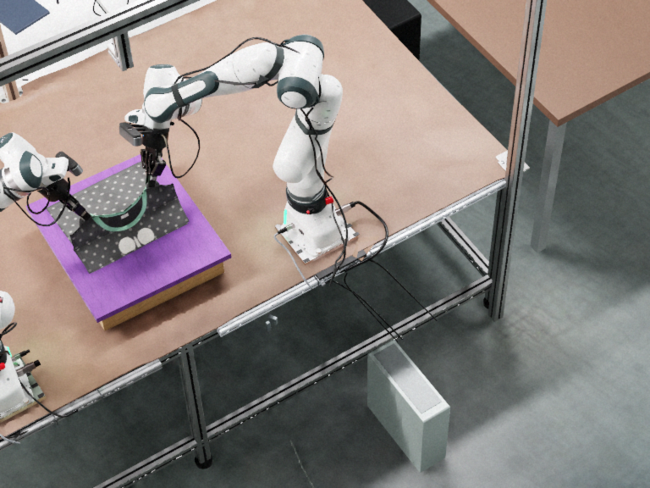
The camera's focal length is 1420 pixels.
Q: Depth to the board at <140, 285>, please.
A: 13.4 feet
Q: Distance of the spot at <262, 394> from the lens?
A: 15.9 feet
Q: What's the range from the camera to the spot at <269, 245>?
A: 14.1 feet
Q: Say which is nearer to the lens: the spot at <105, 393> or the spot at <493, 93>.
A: The spot at <105, 393>
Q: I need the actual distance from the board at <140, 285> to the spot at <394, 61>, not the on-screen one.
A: 4.1 feet
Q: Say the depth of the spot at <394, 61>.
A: 15.7 feet
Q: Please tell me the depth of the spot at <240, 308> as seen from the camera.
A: 13.7 feet
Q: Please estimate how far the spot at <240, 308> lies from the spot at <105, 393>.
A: 1.5 feet
